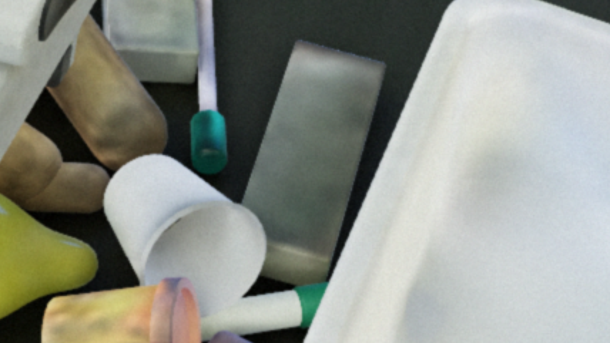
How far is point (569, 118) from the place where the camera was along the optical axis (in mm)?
912

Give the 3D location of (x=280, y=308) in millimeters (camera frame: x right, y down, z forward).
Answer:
(-11, 58, 860)

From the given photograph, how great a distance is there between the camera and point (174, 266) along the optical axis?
87.3cm

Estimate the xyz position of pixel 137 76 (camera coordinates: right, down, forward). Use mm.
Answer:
(-79, -45, 955)

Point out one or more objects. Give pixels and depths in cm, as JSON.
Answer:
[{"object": "white cup", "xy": [188, 221], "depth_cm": 88.9}, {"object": "yellow-orange tapered container", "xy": [143, 339], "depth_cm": 79.1}]

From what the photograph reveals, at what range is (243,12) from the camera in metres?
1.00

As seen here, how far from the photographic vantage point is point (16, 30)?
1.973 ft

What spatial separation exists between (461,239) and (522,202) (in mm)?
39

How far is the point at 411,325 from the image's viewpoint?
2.870 ft

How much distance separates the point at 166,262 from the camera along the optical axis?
0.88 meters

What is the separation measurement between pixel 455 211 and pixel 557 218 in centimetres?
4.9

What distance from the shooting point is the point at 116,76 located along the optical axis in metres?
0.91

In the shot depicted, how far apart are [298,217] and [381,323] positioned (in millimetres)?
83

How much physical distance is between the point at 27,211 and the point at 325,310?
0.19 m

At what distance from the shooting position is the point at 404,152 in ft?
2.68

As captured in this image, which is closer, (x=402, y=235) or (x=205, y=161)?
(x=402, y=235)
